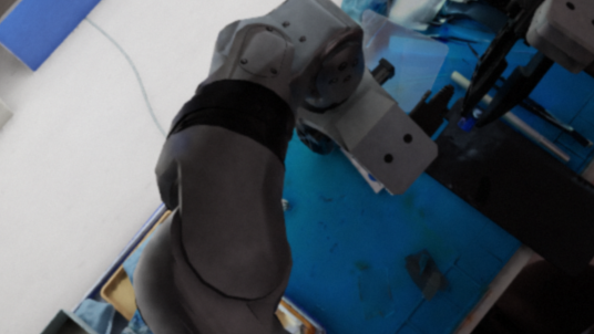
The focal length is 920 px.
* **d(the black phone screen at pixel (530, 187), point (565, 186)) (inches):** 1.1
* **spatial distance point (116, 330) to point (292, 214) (inches):** 6.5
* **point (461, 14) distance from viewpoint (inches):** 30.0
* **depth to the black phone screen at pixel (530, 187) (inches):** 28.3
* **direct distance point (461, 14)–point (586, 32) (inches):** 7.8
* **3D dist point (329, 33) to point (552, 295) (inches):** 19.2
* **camera proximity point (292, 214) vs point (329, 33):** point (329, 33)
